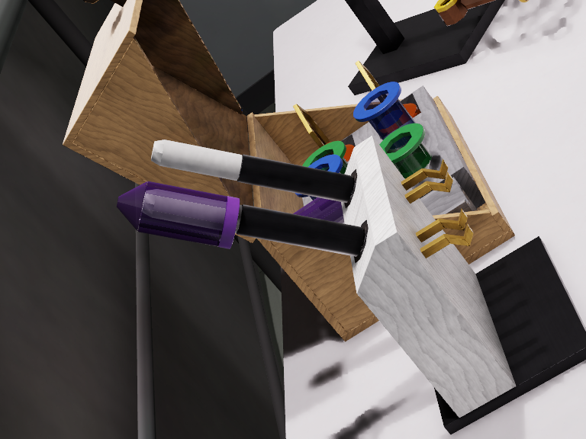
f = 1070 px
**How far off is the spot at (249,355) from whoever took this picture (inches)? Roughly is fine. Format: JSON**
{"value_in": 80}

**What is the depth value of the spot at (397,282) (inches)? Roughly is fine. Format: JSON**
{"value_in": 23}

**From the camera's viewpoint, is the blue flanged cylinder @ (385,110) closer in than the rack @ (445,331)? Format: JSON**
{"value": false}

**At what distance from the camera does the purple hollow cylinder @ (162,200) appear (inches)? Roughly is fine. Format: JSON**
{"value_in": 23}

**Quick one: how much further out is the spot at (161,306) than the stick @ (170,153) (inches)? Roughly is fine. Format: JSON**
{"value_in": 44}

